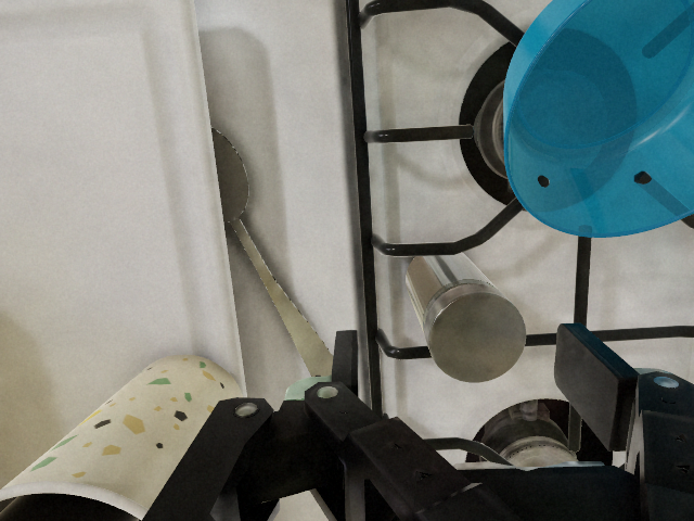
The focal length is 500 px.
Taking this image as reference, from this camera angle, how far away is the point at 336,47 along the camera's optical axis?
0.844 feet

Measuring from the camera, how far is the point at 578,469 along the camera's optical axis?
0.094 meters

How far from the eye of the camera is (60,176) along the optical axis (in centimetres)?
23.2

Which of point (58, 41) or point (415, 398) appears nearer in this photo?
point (58, 41)

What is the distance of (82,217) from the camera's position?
0.778ft

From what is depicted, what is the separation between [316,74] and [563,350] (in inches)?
7.18

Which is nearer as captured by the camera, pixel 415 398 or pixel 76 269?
pixel 76 269

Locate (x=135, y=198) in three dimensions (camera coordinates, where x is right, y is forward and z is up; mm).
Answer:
(-100, 235, 29)

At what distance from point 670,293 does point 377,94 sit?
0.222 metres

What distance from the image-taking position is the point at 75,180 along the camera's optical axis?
23.3 cm

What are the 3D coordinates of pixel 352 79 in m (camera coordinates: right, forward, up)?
(0.003, 0.260, 0.094)

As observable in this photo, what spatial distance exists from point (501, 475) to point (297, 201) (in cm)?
20.6

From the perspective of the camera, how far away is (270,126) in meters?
0.266

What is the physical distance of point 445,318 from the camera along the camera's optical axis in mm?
219

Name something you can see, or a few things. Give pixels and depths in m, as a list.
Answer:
- metal spoon (235, 177): 0.269 m
- grating (380, 7): 0.226 m

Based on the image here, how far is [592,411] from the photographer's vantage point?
13.8 centimetres

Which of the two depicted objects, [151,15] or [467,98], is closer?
[151,15]

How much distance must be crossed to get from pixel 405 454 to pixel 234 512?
34 mm
